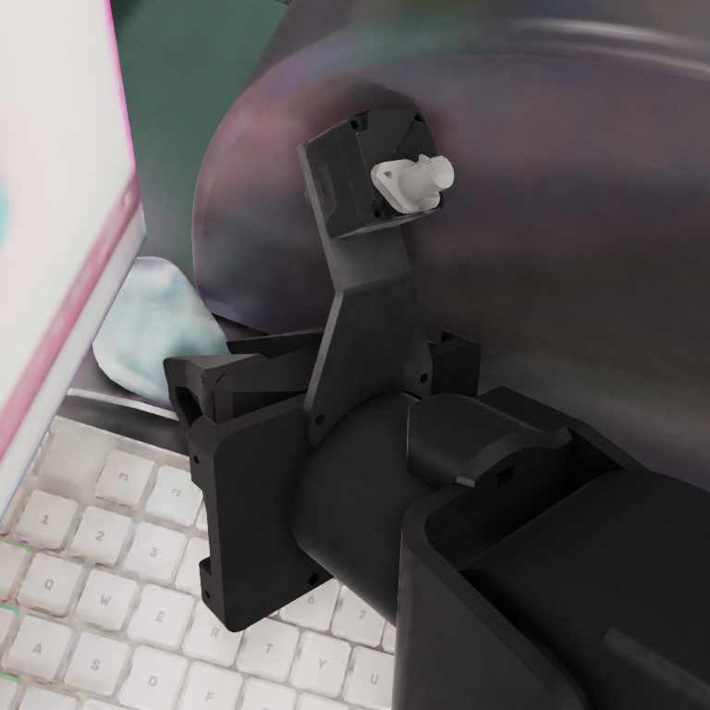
> I'd like the distance from the camera to the surface at (422,275). Answer in centimeters.
Around 24.1 centimeters.
> What distance separates the surface at (304,535) from the camera, in centimeters?
Around 19.6 centimeters.
> Would you say the surface at (147,525) or the surface at (356,537) is farther from the camera?
The surface at (147,525).
> Please tell me whether the surface at (446,18) or the surface at (95,587) is farther from the camera.
The surface at (95,587).
> How far from the camera would you say the surface at (356,514) is, in centimeters?
Around 17.9 centimeters.
> How far do you reckon the surface at (356,514) is from the surface at (356,537), in centimeters?
Around 0.6 centimeters.
